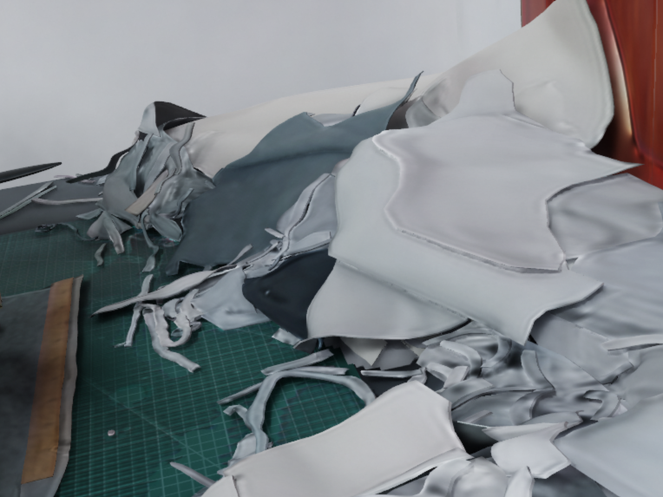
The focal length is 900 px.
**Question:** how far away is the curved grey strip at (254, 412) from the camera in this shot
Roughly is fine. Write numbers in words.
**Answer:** sixty-seven centimetres

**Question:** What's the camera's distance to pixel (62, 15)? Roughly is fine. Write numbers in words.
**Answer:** one hundred thirty-seven centimetres

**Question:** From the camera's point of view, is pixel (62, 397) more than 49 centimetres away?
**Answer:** yep

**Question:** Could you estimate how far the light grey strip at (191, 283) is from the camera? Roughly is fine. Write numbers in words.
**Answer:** eighty-eight centimetres

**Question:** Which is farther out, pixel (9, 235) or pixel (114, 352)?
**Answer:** pixel (9, 235)

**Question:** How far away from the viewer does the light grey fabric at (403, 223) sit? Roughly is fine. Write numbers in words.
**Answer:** seventy-five centimetres

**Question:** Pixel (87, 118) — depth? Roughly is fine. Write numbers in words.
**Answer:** one hundred forty-four centimetres

